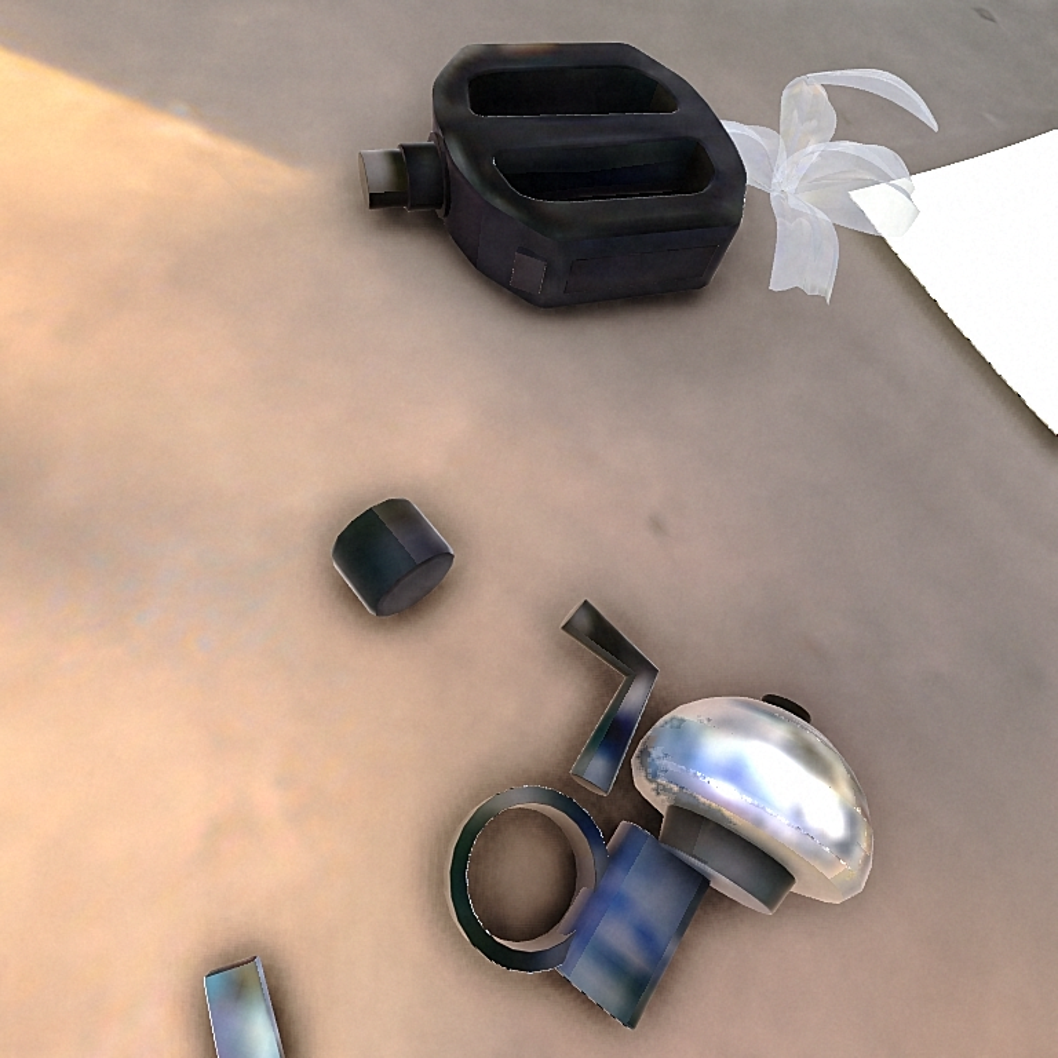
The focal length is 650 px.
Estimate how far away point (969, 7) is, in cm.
29.6
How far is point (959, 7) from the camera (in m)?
0.294
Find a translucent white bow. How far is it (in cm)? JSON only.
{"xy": [846, 200], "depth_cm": 18.0}
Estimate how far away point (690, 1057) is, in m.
0.097
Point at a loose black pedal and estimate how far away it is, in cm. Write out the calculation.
Position in the image: (568, 208)
Opposite edges: (432, 87), (722, 257)
Size in the image = √((722 - 432)² + (257 - 87)²) = 336 px
True size ≈ 8.0 cm
Depth = focal length × true size / size in the image = 650 × 8.0 / 336 = 15.5 cm
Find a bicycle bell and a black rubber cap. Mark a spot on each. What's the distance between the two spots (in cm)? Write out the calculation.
Bicycle bell: at (763, 821), depth ≈ 8.1 cm
Black rubber cap: at (387, 566), depth ≈ 10.3 cm
Offset across the image ≈ 6.0 cm
Depth offset = 10.3 - 8.1 = 2.2 cm
Straight-line distance = √(offset across the image² + depth offset²) = √(6.0² + 2.2²) = 6.4 cm
